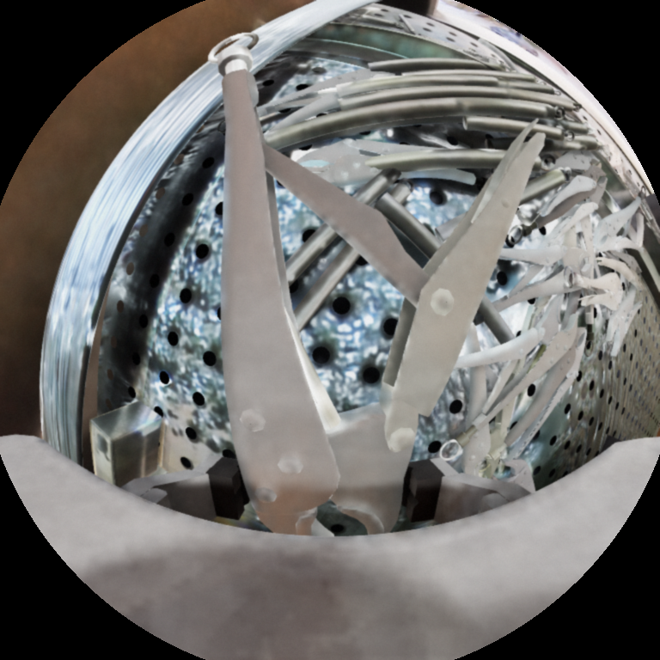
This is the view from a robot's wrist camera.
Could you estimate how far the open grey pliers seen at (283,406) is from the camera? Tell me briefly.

Maybe 61 mm.

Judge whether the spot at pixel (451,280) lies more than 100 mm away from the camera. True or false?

false

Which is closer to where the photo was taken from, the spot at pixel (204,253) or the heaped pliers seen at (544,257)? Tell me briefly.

The heaped pliers seen at (544,257) are nearer.

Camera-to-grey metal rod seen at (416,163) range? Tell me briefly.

Maybe 187 mm.

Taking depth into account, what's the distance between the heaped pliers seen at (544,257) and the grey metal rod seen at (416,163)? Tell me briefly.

Straight line: 173 mm.

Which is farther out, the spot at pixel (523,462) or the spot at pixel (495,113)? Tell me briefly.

The spot at pixel (523,462) sits farther back.

